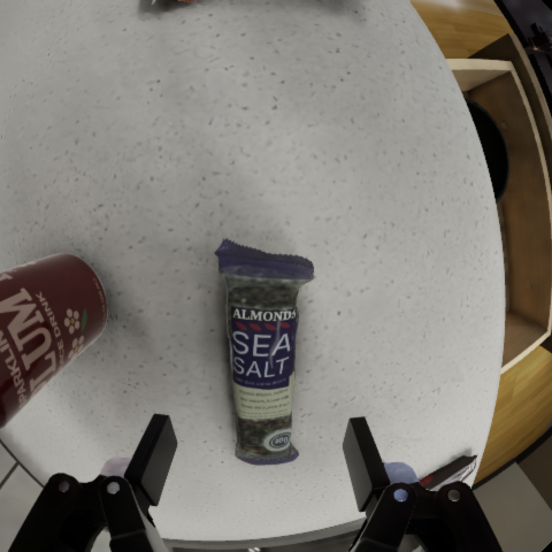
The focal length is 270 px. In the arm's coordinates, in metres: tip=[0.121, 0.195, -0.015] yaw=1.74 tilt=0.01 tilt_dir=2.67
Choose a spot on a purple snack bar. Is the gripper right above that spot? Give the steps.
Purple snack bar: pixel (268, 415)
Where the gripper would land: (260, 393)
Gap right in the picture ≈ 0.004 m
Gap up in the picture ≈ -0.018 m
Picture right, in the arm's axes = (cos(yaw), sin(yaw)) = (cos(1.74), sin(1.74)) = (-0.168, 0.986)
Picture up, in the arm's axes = (-sin(yaw), cos(yaw)) = (-0.986, -0.168)
Move = gap right × picture right + gap up × picture up = 0.004 × (-0.168, 0.986) + (-0.018) × (-0.986, -0.168) = (0.017, 0.007) m
Target = tip + move = (0.121, 0.195) + (0.017, 0.007) = (0.138, 0.202) m
Length of the move = √(0.017² + 0.007²) = 0.018 m
Lined up (within 0.02 m)? 0.018 < 0.02, so yes
